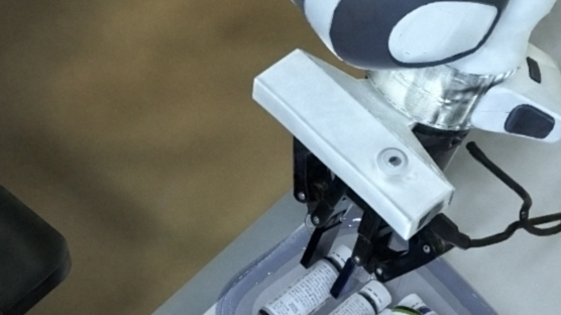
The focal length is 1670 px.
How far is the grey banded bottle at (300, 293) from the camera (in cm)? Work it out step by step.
Real size ≈ 2.4 cm
Endpoints: (291, 282), (313, 309)
Size in pixels = sqrt((313 - 291)^2 + (309 - 282)^2) = 35 px
Distance = focal length * real size / size in pixels = 1670 * 2.4 / 35 = 114.5 cm
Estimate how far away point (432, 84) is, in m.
0.993
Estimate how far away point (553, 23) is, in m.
1.398
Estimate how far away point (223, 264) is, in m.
1.269
